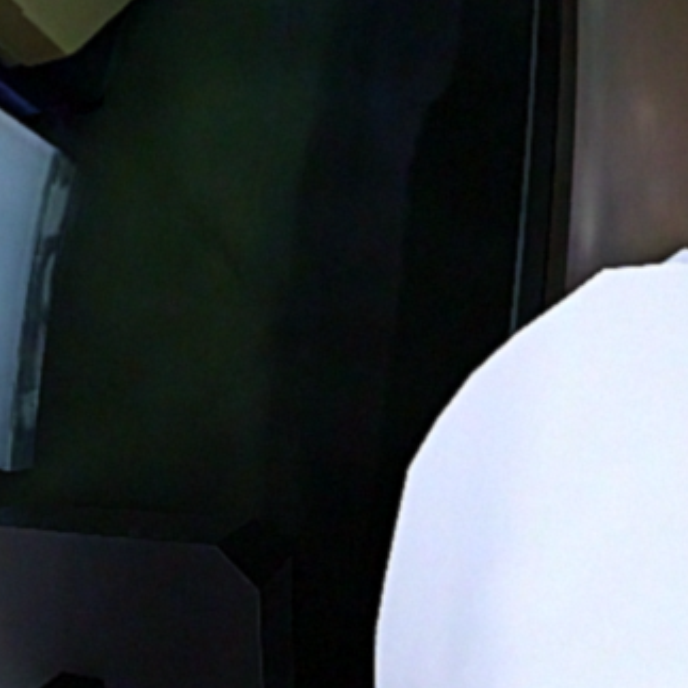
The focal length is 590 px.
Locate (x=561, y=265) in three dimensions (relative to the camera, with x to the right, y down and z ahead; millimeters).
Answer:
(58, -23, 154)

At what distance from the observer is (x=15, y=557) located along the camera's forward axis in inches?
31.36

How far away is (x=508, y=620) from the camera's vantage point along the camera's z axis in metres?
0.13

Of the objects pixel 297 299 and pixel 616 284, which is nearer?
pixel 616 284

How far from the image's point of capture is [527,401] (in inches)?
5.44

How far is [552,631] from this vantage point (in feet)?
0.43

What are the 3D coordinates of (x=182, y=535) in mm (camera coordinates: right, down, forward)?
(-238, 267, 803)

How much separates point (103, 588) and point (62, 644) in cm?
13.5

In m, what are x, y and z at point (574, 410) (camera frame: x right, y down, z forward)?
(0.056, 0.015, 0.136)

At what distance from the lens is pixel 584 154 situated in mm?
152

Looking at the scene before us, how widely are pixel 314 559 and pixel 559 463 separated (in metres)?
0.92

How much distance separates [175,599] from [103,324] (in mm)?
556

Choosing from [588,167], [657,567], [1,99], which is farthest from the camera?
[1,99]

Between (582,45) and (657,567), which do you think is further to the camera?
(582,45)

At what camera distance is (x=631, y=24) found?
15.5cm

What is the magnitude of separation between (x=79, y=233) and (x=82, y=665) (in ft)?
2.61

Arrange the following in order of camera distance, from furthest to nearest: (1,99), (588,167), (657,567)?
1. (1,99)
2. (588,167)
3. (657,567)

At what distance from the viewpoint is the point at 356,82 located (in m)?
1.07

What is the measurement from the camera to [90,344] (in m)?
1.08

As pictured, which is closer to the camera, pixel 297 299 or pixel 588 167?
pixel 588 167

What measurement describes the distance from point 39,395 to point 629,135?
1170 mm

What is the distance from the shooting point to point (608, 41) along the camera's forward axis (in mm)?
155

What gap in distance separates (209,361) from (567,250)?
3.097 ft
